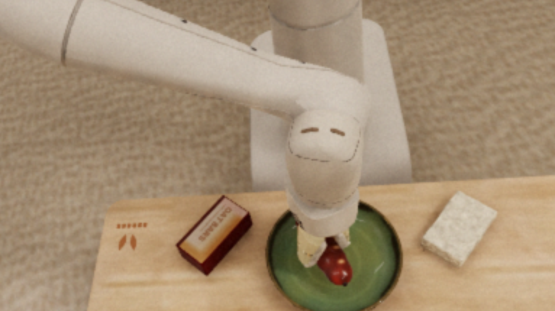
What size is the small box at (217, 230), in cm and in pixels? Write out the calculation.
Real size ≈ 12.3 cm
Edge pixels: (190, 262), (240, 206)
Size in pixels = √((240 - 190)² + (262 - 206)²) = 75 px
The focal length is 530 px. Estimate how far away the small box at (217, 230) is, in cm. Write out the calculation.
Distance from the camera = focal length · real size / size in pixels = 530 · 12.3 / 75 = 86.9 cm
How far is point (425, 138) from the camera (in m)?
1.490
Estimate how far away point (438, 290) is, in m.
0.784
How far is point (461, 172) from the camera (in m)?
1.404
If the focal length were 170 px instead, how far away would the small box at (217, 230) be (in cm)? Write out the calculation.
Distance from the camera = focal length · real size / size in pixels = 170 · 12.3 / 75 = 27.9 cm
